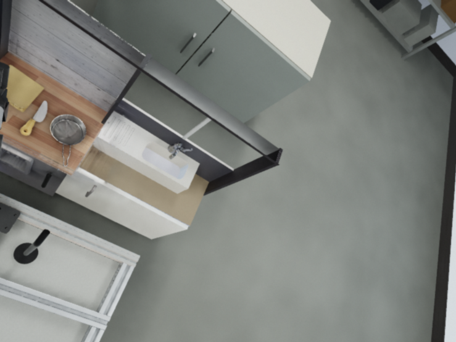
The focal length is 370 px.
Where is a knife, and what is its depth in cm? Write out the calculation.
Pixel: (28, 127)
Opposite edges: (23, 134), (47, 105)
Apparent size = sqrt((47 - 23)^2 + (134 - 105)^2) = 38 px
True size ≈ 12.0 cm
Depth = focal length * true size / apparent size = 370 * 12.0 / 38 = 116.8 cm
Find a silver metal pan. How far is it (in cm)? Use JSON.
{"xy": [65, 125], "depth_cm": 115.7}
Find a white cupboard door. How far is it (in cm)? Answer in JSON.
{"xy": [115, 209], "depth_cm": 147.7}
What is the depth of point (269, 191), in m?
2.239
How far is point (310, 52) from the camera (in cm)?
164.7
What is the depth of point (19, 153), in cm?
117.0
